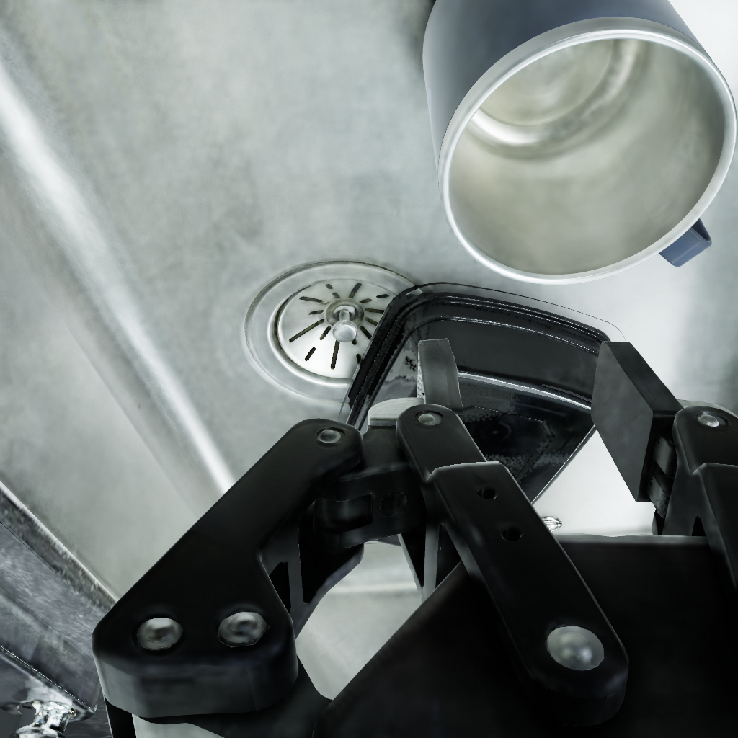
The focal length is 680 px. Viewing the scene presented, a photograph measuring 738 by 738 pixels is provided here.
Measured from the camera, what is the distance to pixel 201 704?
0.079 meters

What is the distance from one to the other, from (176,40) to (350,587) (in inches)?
17.85

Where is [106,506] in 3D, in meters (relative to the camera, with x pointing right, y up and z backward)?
(-0.141, -0.074, -0.364)

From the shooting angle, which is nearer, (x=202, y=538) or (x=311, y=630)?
(x=202, y=538)

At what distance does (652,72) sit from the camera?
25.5 centimetres

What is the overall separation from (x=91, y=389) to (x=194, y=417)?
97mm

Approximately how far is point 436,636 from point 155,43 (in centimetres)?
27.5

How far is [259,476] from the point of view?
0.110 metres

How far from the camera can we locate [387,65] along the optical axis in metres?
0.286

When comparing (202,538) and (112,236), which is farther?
(112,236)

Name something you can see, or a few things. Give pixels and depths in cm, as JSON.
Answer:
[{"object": "blue mug", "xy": [557, 154], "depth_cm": 28.9}]

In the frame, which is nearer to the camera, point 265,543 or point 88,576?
point 265,543

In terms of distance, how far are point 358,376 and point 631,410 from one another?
0.973ft

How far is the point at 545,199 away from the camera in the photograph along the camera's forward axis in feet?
0.898

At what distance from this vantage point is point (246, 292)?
0.381 m

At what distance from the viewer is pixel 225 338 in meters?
0.406

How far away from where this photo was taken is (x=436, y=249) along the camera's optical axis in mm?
359

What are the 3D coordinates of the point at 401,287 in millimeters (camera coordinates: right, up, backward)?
(18, 46, -382)
